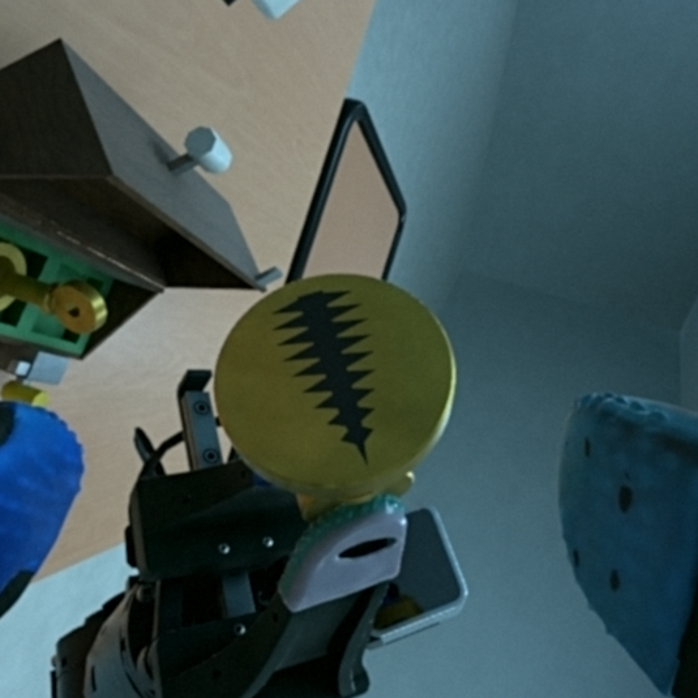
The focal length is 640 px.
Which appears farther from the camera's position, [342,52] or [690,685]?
[342,52]

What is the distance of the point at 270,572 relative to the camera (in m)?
0.23

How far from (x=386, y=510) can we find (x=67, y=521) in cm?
43.8

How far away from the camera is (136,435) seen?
0.34 meters

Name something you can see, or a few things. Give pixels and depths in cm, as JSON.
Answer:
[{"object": "fern seal", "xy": [307, 415], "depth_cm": 10.3}]

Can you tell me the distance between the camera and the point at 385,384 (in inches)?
4.11

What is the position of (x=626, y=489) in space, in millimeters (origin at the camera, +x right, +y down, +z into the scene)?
(30, 15, 67)

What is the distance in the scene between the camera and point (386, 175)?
100.1 centimetres

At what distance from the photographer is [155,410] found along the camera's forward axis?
1.920 ft

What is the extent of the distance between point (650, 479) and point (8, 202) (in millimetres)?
301

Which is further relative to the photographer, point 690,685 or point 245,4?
point 245,4

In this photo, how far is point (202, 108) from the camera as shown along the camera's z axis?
1.634ft

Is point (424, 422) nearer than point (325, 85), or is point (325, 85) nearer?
point (424, 422)

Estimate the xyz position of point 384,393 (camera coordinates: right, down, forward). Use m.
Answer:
(0.006, 0.007, 0.104)

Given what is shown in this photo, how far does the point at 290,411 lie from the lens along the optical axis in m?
0.10

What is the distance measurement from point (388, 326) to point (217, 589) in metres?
0.14

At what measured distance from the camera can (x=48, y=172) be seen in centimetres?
25.2

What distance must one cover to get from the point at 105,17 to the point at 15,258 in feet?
0.50
